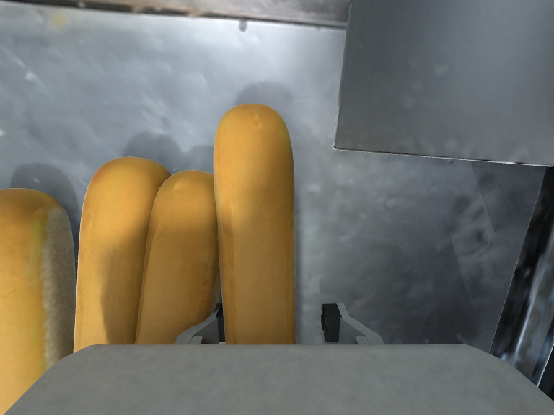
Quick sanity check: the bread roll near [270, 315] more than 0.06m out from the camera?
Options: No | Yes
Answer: Yes
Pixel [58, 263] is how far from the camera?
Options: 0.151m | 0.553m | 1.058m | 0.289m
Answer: 0.151m
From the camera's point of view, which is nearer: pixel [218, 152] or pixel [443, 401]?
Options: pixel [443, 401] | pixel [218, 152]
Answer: pixel [443, 401]
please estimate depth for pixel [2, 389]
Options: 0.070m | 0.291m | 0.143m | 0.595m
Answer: 0.143m
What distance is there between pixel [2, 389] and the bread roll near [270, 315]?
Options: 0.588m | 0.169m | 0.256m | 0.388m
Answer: 0.169m
